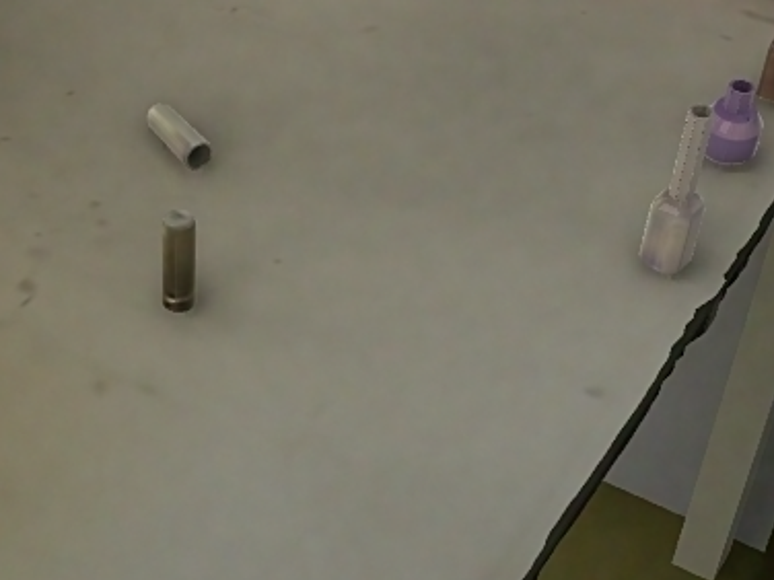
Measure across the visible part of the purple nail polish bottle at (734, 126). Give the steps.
Actual span ≈ 4.4 cm
Endpoints: (730, 164), (741, 78)
Span in pixels = sqrt((741 - 730)^2 + (164 - 78)^2) = 87 px
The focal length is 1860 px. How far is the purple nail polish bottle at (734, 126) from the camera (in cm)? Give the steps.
Distance = focal length * actual span / span in pixels = 1860 * 4.4 / 87 = 94.1 cm
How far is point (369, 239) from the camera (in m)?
0.918
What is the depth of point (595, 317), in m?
0.879
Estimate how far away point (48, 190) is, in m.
0.944
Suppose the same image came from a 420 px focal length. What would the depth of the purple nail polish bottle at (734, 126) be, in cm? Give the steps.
Distance = focal length * actual span / span in pixels = 420 * 4.4 / 87 = 21.2 cm
